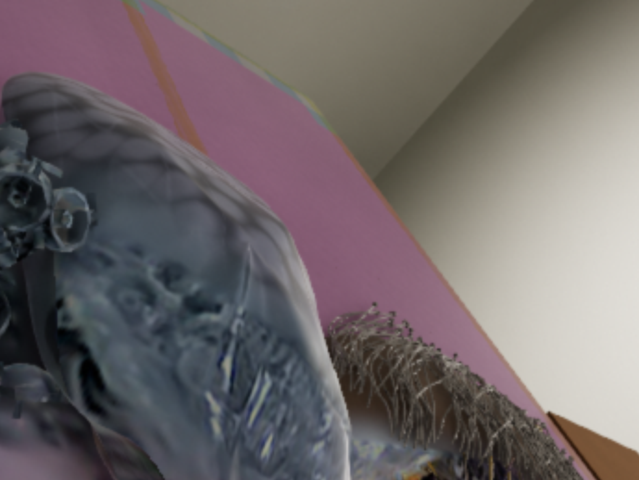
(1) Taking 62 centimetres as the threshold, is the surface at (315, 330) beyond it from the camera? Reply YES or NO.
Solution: NO
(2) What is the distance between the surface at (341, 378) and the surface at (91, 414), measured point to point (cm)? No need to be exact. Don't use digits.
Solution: Twenty centimetres
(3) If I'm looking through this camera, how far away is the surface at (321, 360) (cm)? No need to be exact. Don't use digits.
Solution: Thirty-three centimetres
